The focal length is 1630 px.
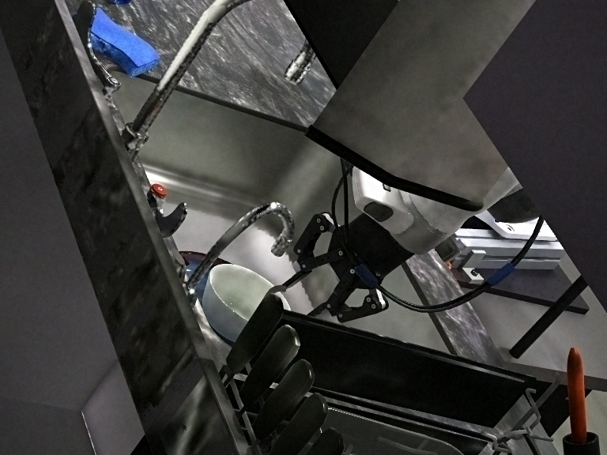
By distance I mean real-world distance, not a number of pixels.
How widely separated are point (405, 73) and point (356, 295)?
2.661ft

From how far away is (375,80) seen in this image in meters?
1.39

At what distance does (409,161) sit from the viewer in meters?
1.42

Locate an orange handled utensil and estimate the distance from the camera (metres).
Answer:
[576, 385], 1.690 metres

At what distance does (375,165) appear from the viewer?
1424mm

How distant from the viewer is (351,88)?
1.39 meters

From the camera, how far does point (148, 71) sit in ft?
6.93

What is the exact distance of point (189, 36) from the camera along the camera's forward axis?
1748 mm

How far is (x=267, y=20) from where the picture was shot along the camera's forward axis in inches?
97.84

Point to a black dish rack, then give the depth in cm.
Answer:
[322,352], 157.9 cm

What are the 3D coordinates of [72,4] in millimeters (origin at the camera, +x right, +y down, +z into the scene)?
(-304, -293, 2141)

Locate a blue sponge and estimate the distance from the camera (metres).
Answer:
(102,35), 2.073 metres

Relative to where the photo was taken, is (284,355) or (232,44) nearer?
(284,355)

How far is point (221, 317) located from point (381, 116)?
2.024 feet

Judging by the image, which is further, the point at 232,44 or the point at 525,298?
the point at 525,298

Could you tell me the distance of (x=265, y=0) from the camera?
2546 millimetres

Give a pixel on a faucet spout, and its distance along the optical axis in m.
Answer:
(168, 88), 1.772 m

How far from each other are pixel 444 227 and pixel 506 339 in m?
0.58

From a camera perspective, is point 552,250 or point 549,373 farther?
point 552,250

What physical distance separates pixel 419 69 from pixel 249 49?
1.00 metres

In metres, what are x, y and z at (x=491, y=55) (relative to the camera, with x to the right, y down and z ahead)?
(0.158, -0.145, 1.373)
